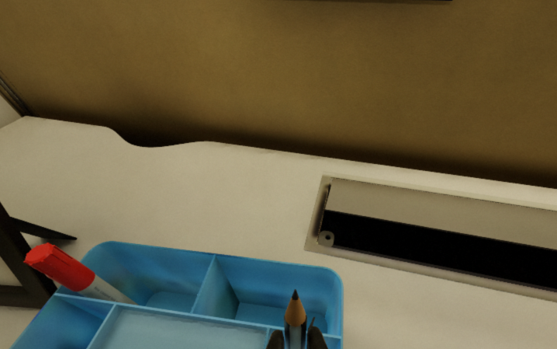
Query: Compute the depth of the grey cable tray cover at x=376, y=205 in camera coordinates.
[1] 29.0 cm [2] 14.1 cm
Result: 1
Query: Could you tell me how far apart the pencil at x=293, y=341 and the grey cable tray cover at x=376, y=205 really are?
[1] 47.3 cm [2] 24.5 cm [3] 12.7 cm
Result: 2
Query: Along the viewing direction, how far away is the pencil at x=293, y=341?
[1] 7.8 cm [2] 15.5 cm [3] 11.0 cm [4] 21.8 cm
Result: 1
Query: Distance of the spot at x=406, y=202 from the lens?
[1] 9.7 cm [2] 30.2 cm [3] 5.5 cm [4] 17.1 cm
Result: 2
